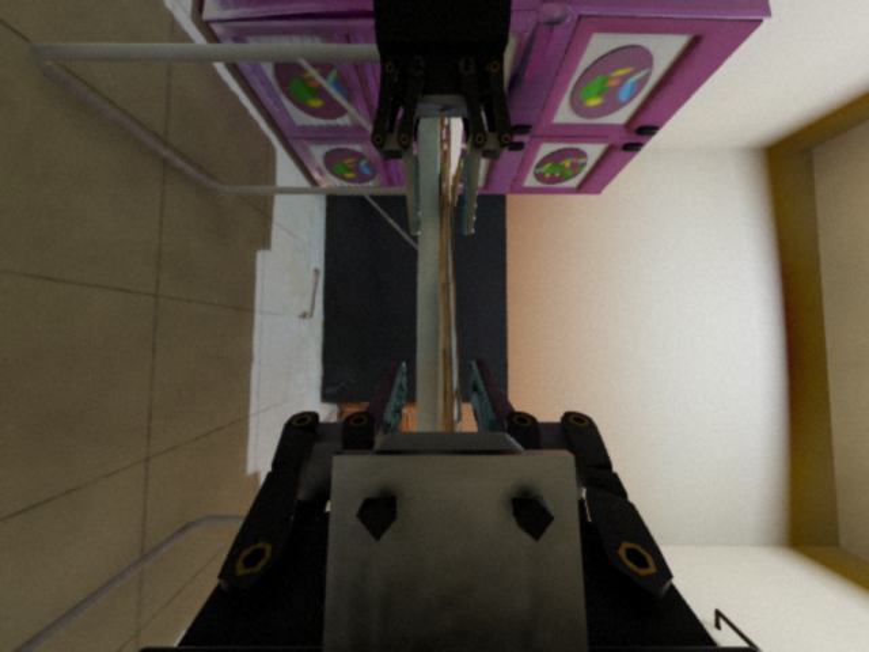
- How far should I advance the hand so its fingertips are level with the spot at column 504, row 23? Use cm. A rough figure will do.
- 8 cm
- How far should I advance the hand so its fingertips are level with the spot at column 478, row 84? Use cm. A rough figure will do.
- 9 cm
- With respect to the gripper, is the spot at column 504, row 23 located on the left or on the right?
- Right
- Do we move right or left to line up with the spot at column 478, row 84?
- Right
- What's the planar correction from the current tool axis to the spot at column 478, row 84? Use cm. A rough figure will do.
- Right: 3 cm and up: 19 cm
